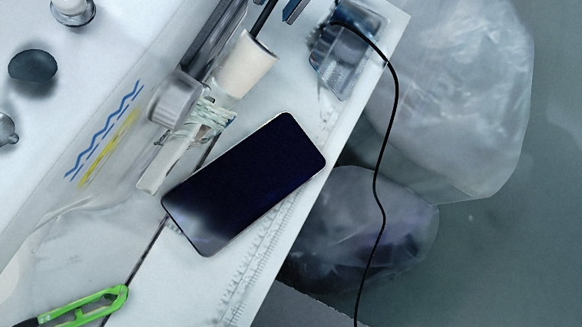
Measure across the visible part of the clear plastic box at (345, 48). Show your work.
Actual span ≈ 5.8 cm
Opposite edges: (321, 34), (366, 61)
Apparent span = √((366 - 321)² + (61 - 34)²) = 52 px
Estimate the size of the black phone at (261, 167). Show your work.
Actual span ≈ 15.8 cm
Opposite edges: (180, 230), (307, 133)
Apparent span = √((307 - 180)² + (230 - 133)²) = 160 px
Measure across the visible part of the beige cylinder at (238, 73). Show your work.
Actual span ≈ 3.5 cm
Opposite edges: (222, 58), (252, 86)
Apparent span = √((252 - 222)² + (86 - 58)²) = 41 px
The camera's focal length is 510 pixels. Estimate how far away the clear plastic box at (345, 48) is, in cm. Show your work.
Distance from the camera = focal length × actual span / apparent span = 510 × 5.8 / 52 = 56.9 cm
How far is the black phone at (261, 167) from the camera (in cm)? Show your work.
Distance from the camera = focal length × actual span / apparent span = 510 × 15.8 / 160 = 50.4 cm
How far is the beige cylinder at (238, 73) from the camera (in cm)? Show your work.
Distance from the camera = focal length × actual span / apparent span = 510 × 3.5 / 41 = 43.5 cm
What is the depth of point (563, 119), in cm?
157.5
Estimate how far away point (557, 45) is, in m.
1.621
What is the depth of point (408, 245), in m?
1.255
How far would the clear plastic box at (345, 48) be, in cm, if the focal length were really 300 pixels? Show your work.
Distance from the camera = focal length × actual span / apparent span = 300 × 5.8 / 52 = 33.5 cm
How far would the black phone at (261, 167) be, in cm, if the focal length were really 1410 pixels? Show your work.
Distance from the camera = focal length × actual span / apparent span = 1410 × 15.8 / 160 = 139.2 cm
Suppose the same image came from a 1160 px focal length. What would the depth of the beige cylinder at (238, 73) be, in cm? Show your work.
Distance from the camera = focal length × actual span / apparent span = 1160 × 3.5 / 41 = 99.0 cm
